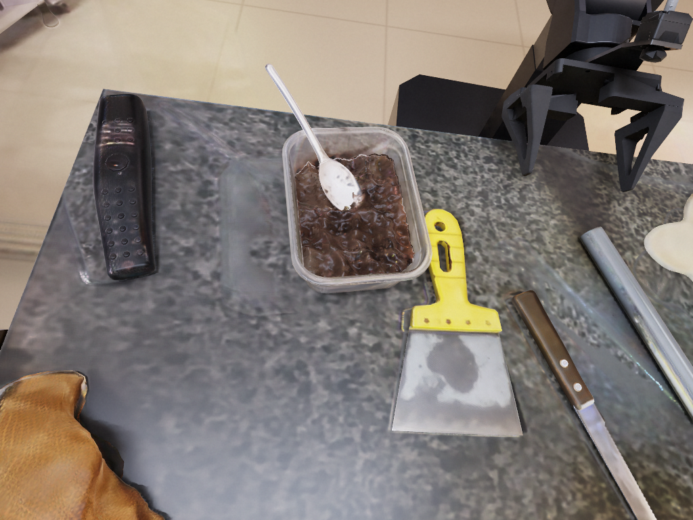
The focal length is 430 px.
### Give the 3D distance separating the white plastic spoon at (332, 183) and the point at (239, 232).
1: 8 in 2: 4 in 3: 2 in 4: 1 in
2

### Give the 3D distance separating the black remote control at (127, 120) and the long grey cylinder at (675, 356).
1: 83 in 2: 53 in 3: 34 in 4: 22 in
4

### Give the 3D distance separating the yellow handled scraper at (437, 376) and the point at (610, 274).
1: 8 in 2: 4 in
1

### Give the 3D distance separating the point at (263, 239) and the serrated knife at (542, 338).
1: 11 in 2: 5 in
1

